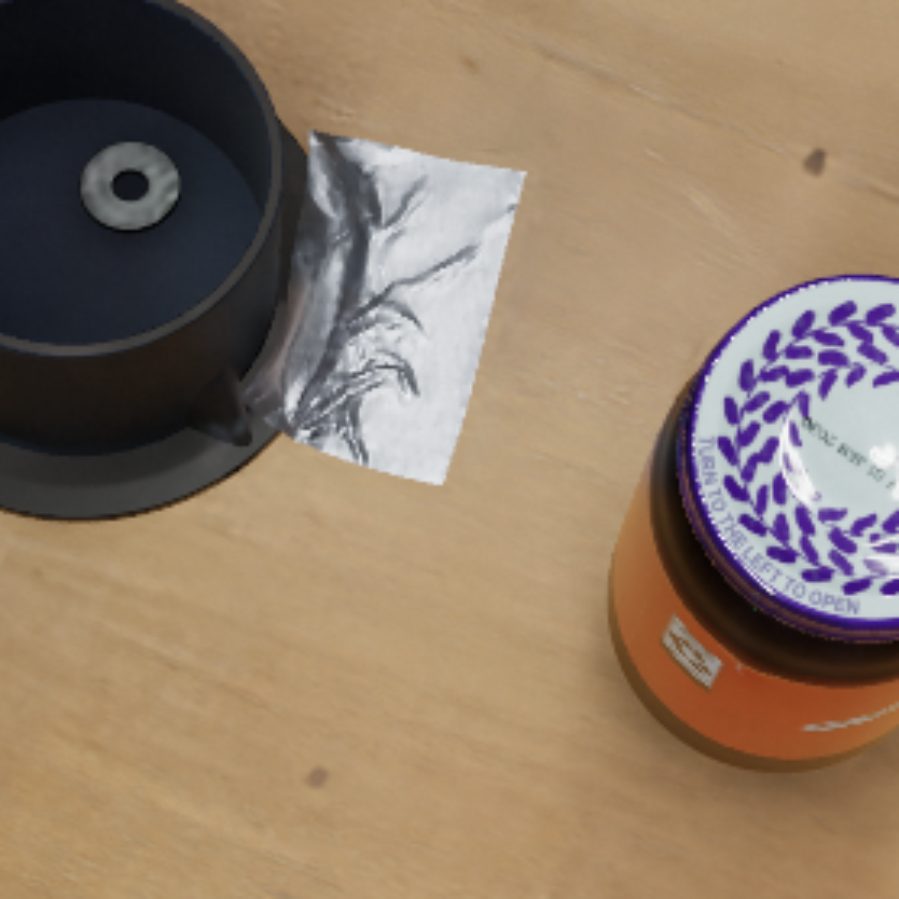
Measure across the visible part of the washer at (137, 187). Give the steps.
True span: about 2.1 cm
Edges: (78, 187), (181, 187)
Span in pixels = 181 - 78 = 103 px
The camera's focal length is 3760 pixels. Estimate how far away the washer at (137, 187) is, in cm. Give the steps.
Depth = focal length * true span / span in pixels = 3760 * 2.1 / 103 = 76.7 cm
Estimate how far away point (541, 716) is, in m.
0.77
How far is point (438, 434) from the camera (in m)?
0.79
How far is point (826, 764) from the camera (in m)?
0.76
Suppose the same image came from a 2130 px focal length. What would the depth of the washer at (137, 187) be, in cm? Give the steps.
Depth = focal length * true span / span in pixels = 2130 * 2.1 / 103 = 43.4 cm
